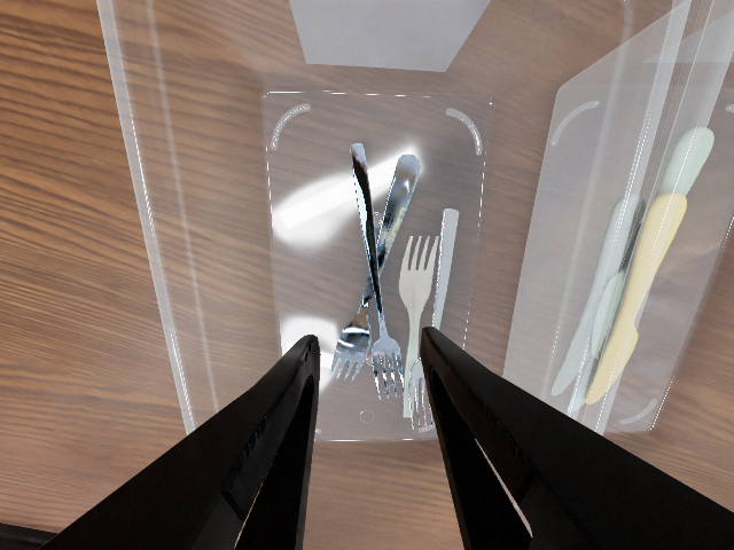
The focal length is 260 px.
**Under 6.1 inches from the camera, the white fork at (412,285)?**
No.

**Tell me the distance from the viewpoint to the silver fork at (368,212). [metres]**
Around 0.184 metres.

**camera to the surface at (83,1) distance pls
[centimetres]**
Around 15.8 centimetres.

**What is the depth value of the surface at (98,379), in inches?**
Around 9.0 inches.

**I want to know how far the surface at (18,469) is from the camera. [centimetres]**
Around 25.1 centimetres.

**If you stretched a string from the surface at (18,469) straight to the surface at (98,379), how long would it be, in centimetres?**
Around 14.0 centimetres.

